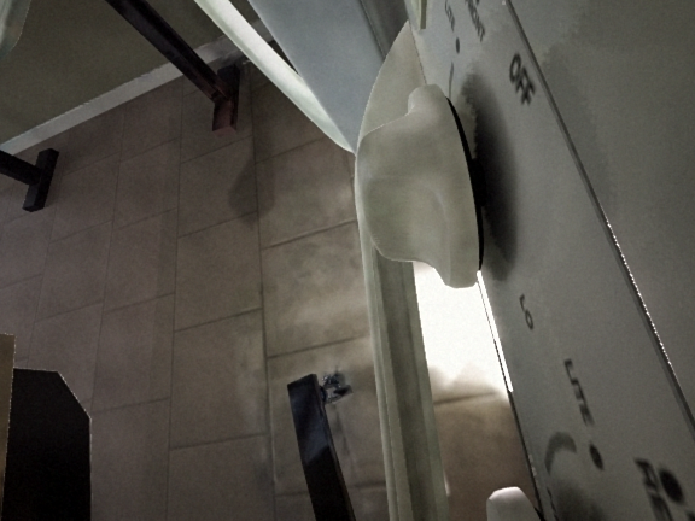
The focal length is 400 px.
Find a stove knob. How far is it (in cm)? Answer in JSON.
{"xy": [421, 163], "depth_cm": 7.9}
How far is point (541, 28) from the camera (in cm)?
5.5
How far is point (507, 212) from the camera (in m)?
0.08
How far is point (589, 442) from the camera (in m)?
0.06
